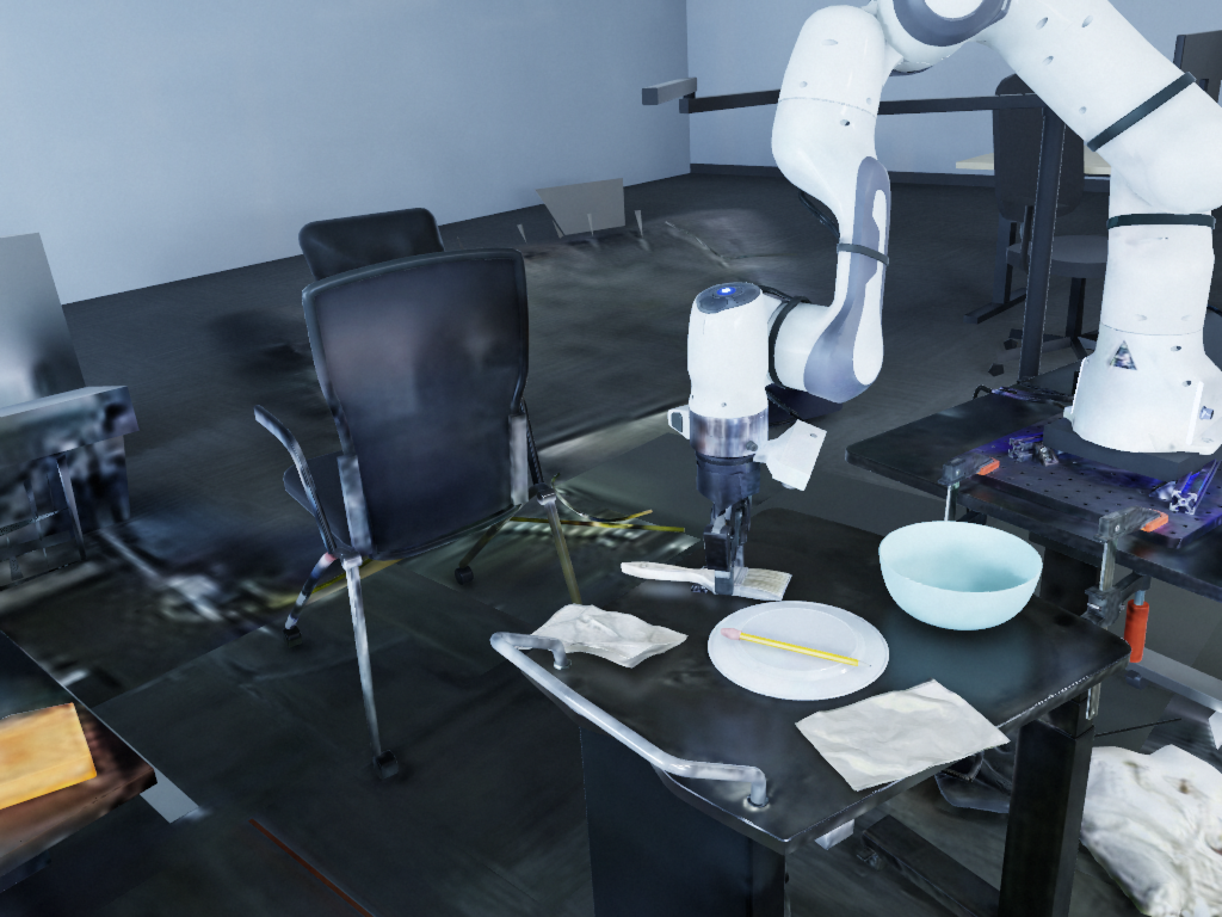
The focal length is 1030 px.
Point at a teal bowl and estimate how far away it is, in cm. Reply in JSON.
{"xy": [944, 583], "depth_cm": 120.7}
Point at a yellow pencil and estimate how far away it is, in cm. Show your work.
Position in the image: (729, 634)
Endpoints: (721, 631), (866, 662)
Span in the image = sqrt((866 - 721)^2 + (662 - 631)^2) = 148 px
Physical span: about 15.5 cm
Distance = focal length * physical span / span in the image = 1030 * 15.5 / 148 = 107.9 cm
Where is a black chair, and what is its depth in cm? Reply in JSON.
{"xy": [464, 443], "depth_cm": 206.7}
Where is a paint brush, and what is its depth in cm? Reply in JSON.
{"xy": [753, 585], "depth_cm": 120.8}
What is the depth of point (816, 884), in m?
1.711
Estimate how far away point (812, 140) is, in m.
1.105
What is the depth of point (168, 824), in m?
1.933
